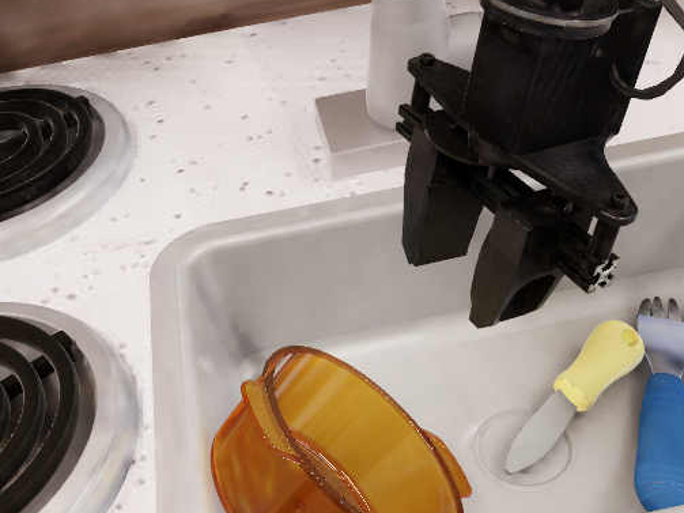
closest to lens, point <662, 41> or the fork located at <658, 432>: The fork located at <658, 432>
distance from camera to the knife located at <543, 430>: 14.7 inches
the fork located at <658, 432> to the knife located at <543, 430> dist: 1.7 inches
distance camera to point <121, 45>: 20.7 inches
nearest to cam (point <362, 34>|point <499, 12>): Point <499, 12>
